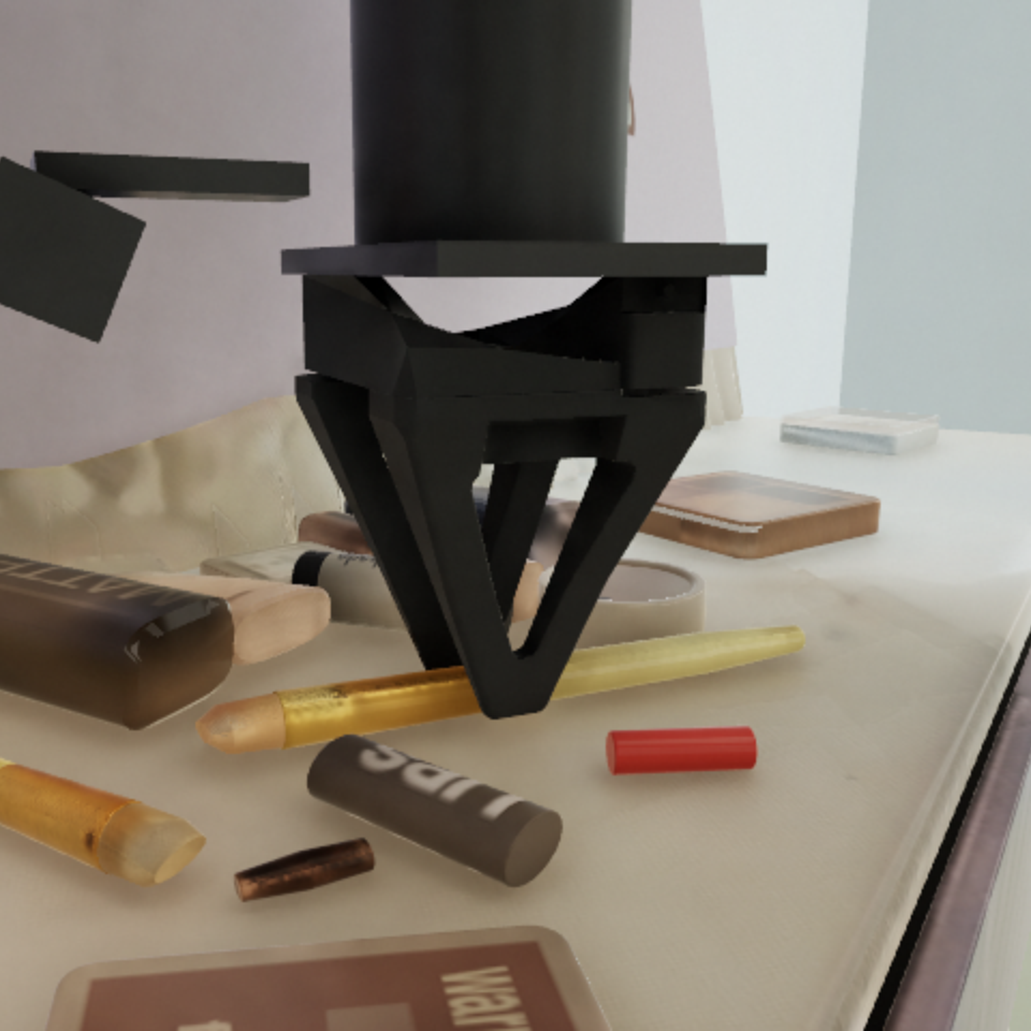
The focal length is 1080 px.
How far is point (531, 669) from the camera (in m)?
0.24
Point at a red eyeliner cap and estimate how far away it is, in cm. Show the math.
Pixel: (694, 750)
Endpoints: (606, 753), (755, 746)
Size in the image = √((755 − 606)² + (753 − 746)²) = 149 px
Physical size ≈ 3.1 cm
Depth = focal length × physical size ÷ size in the image = 1080 × 3.1 ÷ 149 = 22.5 cm
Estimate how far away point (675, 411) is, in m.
0.22
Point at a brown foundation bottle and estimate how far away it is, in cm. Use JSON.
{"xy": [108, 641], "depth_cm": 24.1}
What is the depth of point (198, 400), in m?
0.39
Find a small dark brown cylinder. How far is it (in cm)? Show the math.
Pixel: (303, 868)
Endpoints: (234, 888), (373, 853)
Size in the image = √((373 − 234)² + (888 − 853)²) = 143 px
Physical size ≈ 2.4 cm
Depth = focal length × physical size ÷ size in the image = 1080 × 2.4 ÷ 143 = 18.1 cm
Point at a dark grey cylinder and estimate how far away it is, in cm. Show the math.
Pixel: (452, 817)
Endpoints: (419, 846), (448, 769)
Size in the image = √((448 − 419)² + (846 − 769)²) = 82 px
Physical size ≈ 1.4 cm
Depth = focal length × physical size ÷ size in the image = 1080 × 1.4 ÷ 82 = 18.4 cm
